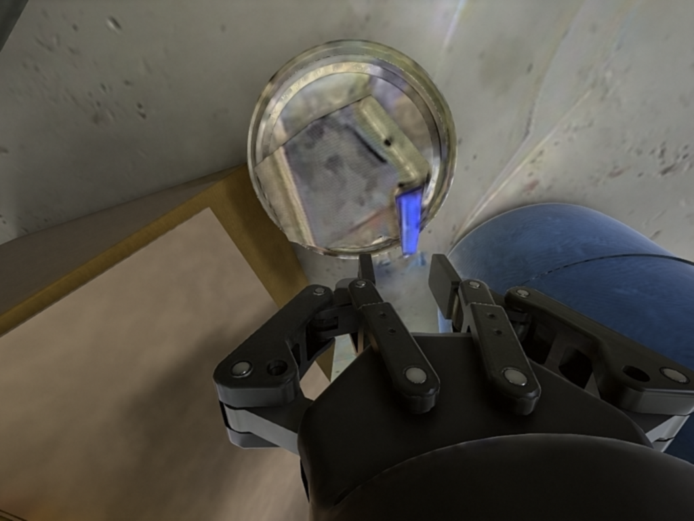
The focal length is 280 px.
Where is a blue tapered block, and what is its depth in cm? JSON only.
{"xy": [408, 222], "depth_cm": 21.6}
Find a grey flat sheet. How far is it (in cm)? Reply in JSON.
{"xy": [342, 171], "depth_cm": 20.5}
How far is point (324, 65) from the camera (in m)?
0.177
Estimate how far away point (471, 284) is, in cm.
12.2
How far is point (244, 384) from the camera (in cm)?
7.4
